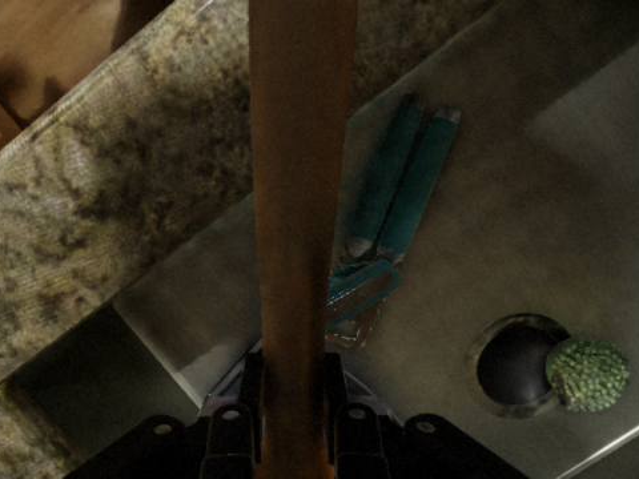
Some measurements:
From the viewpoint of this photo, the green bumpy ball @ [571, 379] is thirty-eight centimetres away.
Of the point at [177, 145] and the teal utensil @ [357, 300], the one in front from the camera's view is the point at [177, 145].
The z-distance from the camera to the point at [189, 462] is twelve centimetres.
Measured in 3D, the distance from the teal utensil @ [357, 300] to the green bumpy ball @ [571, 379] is twenty centimetres.
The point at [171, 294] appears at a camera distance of thirty-eight centimetres.
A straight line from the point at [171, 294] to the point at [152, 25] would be twenty-four centimetres long.
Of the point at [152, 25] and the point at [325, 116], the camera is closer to the point at [325, 116].
